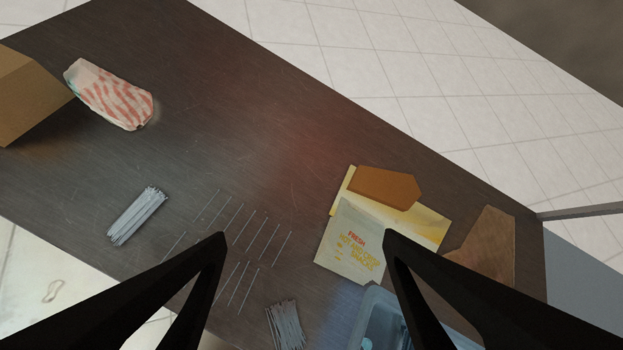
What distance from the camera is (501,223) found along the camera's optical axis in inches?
30.37

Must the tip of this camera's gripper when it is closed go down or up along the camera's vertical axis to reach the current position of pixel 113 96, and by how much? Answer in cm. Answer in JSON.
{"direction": "up", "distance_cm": 25.8}

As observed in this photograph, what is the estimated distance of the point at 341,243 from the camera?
1.781 feet

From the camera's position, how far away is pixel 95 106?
0.570 m

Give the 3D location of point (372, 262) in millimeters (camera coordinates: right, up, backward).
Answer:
(170, -243, -545)

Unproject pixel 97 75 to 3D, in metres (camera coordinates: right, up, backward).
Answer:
(-0.626, 0.293, -0.574)

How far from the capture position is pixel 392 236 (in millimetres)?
101

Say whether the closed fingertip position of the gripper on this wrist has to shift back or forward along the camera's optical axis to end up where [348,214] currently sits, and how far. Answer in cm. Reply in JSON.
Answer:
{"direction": "forward", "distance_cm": 50.6}

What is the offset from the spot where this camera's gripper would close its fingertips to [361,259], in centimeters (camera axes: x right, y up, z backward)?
(14.2, -19.8, -42.9)

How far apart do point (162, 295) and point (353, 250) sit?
0.535m

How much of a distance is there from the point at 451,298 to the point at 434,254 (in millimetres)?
17

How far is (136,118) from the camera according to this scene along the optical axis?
587 mm

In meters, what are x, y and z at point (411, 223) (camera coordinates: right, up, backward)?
(0.358, -0.173, -0.701)

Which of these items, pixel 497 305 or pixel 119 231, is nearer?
pixel 497 305

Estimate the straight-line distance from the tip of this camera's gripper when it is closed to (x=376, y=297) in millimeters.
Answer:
504

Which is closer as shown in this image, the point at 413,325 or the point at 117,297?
the point at 117,297

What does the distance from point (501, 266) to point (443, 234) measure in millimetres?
216

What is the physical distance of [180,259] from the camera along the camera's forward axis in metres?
0.074

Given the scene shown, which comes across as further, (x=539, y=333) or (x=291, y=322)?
(x=291, y=322)

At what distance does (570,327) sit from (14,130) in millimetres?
956

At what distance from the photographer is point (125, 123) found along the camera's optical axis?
0.580m

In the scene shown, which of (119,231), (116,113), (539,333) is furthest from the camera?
(116,113)

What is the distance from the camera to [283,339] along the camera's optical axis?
49.6cm

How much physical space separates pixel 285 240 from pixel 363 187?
1.018 feet

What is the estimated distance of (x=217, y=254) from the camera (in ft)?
0.325

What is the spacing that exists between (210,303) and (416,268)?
0.094 meters

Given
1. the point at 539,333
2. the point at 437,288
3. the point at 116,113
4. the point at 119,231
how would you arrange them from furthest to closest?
the point at 116,113, the point at 119,231, the point at 437,288, the point at 539,333
